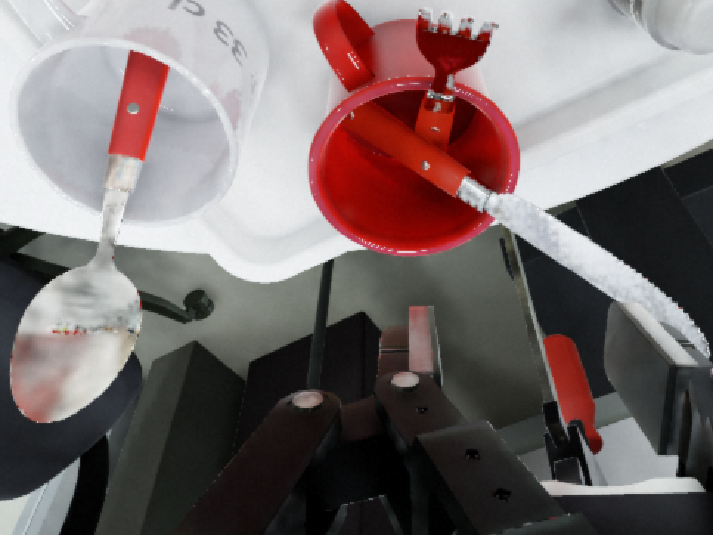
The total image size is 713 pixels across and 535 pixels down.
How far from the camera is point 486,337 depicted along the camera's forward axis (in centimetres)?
153.4

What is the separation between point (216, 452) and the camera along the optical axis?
144.8 centimetres

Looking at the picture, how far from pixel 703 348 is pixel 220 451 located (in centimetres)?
135.8

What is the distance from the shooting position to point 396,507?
119mm

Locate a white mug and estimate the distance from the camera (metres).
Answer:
[149, 21], 0.232 metres

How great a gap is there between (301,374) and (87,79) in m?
1.195

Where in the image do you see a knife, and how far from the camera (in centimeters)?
(549, 234), 26.3 centimeters

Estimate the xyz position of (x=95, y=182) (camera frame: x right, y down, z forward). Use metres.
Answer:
(-0.109, -0.036, 0.274)

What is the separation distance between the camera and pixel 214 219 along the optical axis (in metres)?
0.365

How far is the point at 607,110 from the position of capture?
1.005 feet

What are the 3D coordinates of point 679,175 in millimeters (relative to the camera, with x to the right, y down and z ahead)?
(551, -157, 1016)

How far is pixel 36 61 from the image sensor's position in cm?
22.2

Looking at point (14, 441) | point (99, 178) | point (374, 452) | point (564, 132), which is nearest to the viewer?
point (374, 452)

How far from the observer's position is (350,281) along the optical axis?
1418 mm

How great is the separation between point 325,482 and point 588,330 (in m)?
1.174

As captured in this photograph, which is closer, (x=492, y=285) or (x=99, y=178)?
(x=99, y=178)

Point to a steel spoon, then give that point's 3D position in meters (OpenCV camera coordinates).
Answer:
[86,345], at (-0.102, 0.029, 0.251)

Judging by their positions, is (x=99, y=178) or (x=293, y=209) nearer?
(x=99, y=178)

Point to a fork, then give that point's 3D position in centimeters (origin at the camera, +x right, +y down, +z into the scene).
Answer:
[436,105], at (3.3, -6.6, 25.1)

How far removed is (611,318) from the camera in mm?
159

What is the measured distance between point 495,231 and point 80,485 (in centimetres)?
87.3
